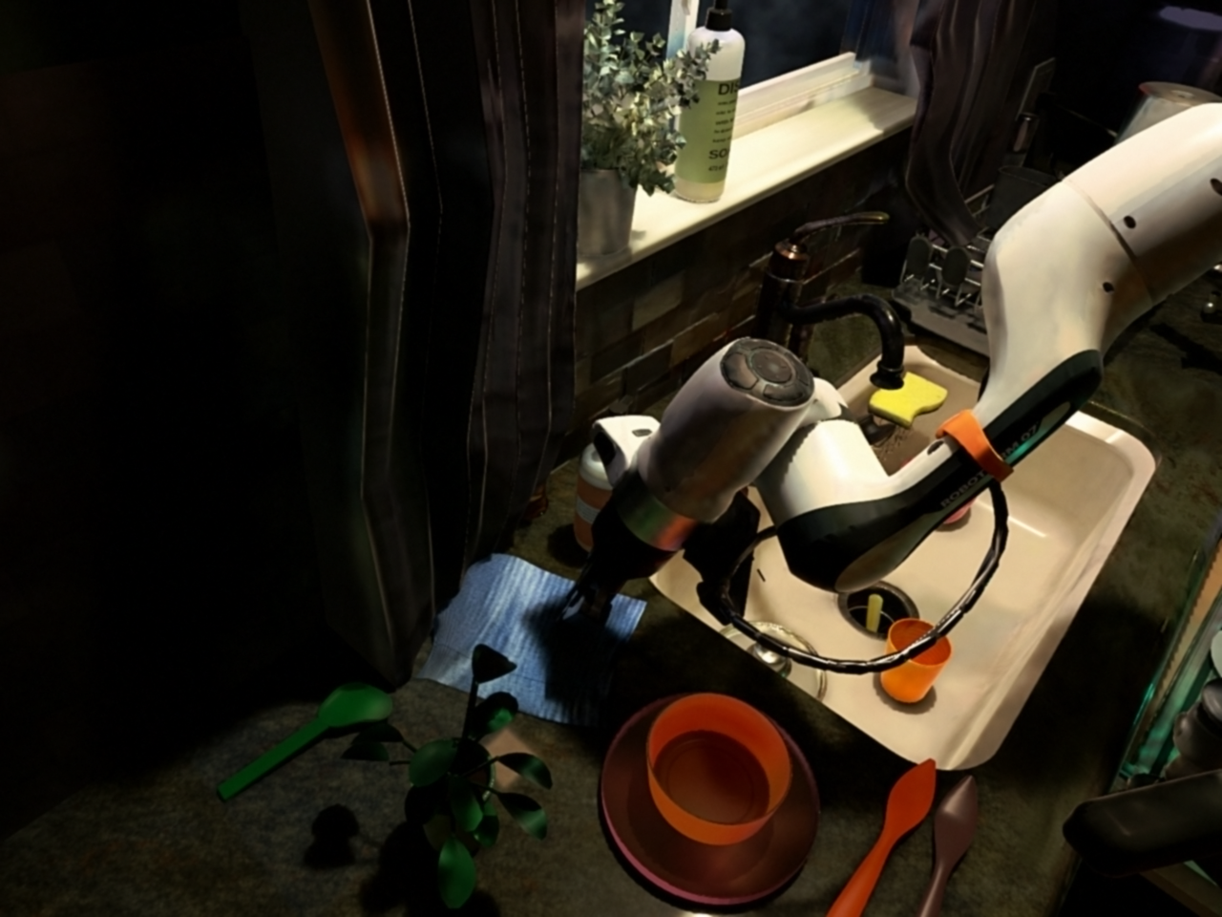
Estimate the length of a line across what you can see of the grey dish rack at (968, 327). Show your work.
True span ~ 12.9 cm
Opposite edges: (934, 333), (970, 252)
Apparent span = sqrt((970 - 934)**2 + (333 - 252)**2) = 89 px
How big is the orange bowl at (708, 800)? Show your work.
True span ~ 12.1 cm
Opposite edges: (659, 711), (767, 819)
Apparent span = sqrt((767 - 659)**2 + (819 - 711)**2) = 153 px
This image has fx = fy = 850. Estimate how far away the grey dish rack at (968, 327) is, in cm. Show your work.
Depth = focal length * true span / apparent span = 850 * 12.9 / 89 = 123.2 cm
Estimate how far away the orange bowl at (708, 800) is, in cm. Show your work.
Depth = focal length * true span / apparent span = 850 * 12.1 / 153 = 67.2 cm
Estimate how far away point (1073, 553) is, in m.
1.249
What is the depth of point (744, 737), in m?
0.746
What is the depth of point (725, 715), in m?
0.745
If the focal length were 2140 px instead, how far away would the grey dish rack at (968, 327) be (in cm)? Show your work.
Depth = focal length * true span / apparent span = 2140 * 12.9 / 89 = 310.2 cm
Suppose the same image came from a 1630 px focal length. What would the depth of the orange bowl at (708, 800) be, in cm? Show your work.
Depth = focal length * true span / apparent span = 1630 * 12.1 / 153 = 128.9 cm
